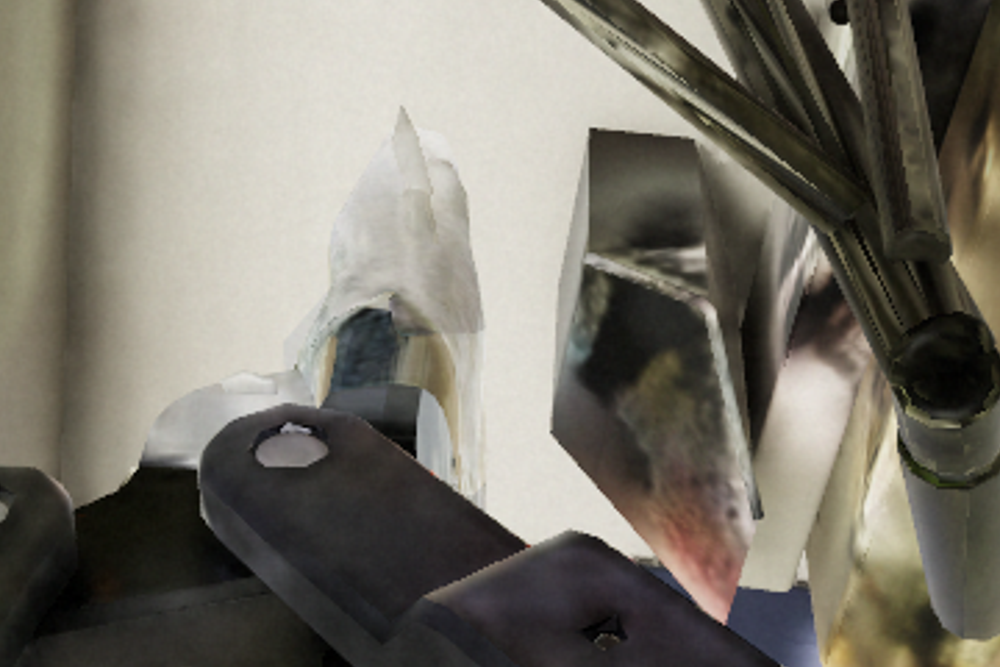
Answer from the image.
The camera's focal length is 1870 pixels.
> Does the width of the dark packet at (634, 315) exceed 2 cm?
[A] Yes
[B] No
A
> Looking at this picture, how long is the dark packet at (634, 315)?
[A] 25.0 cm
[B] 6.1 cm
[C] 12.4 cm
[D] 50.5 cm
C
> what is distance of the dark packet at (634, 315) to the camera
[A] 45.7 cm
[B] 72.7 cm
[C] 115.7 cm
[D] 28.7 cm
A
